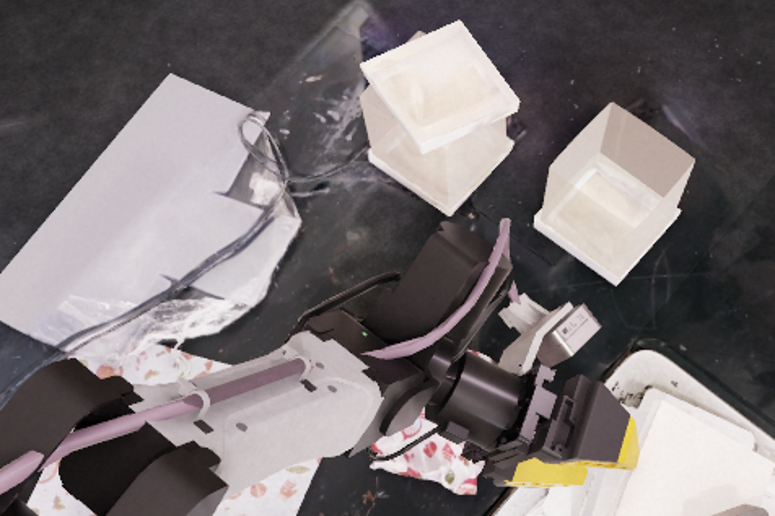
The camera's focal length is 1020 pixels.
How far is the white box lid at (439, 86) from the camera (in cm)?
94.7
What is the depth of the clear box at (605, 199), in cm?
92.5
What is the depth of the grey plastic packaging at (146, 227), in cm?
97.1
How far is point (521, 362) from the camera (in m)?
0.730
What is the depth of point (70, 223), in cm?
93.9
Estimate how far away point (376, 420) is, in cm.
61.6
